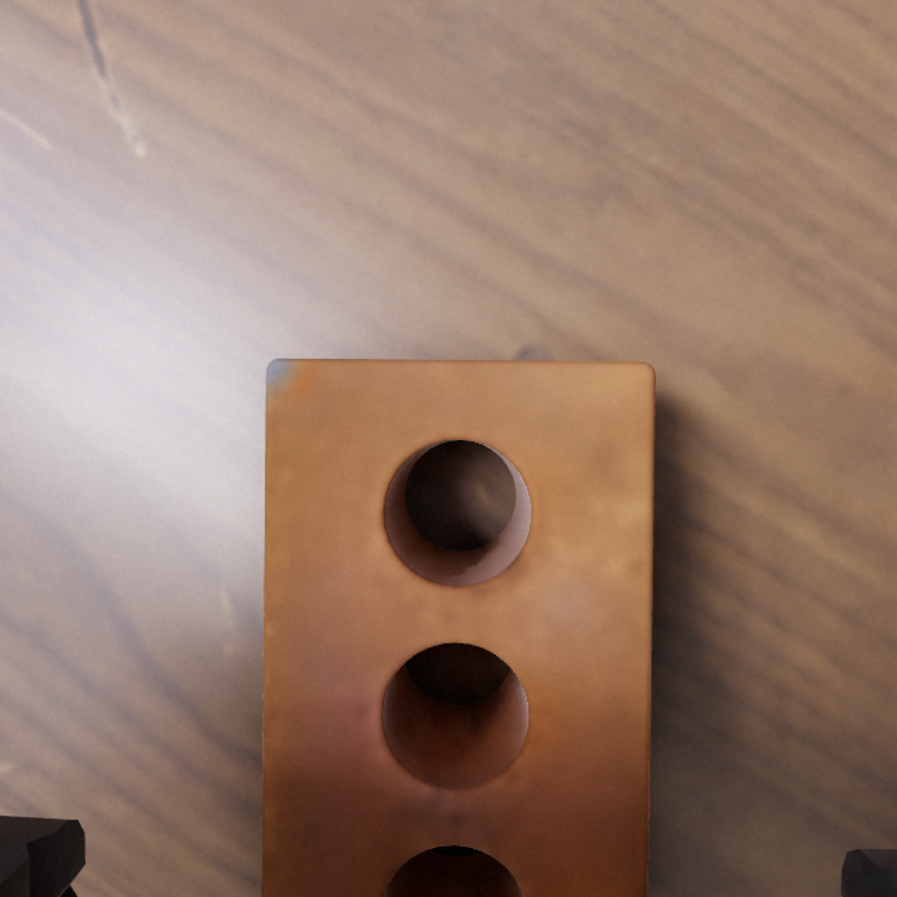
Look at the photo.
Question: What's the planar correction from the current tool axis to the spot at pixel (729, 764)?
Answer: 0.049 metres right, 0.013 metres down.

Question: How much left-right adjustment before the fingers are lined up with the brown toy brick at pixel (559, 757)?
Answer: 0.014 metres right.

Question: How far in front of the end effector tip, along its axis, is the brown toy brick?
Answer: About 0.029 metres.

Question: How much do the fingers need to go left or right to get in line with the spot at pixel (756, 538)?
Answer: 0.054 metres right.

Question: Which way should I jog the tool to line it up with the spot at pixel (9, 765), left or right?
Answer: Left.

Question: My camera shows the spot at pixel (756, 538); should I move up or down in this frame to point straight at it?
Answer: Up.

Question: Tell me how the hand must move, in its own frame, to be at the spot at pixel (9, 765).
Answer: 0.086 metres left, 0.015 metres down, 0.067 metres forward.

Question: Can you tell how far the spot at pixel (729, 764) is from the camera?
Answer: About 0.152 metres.

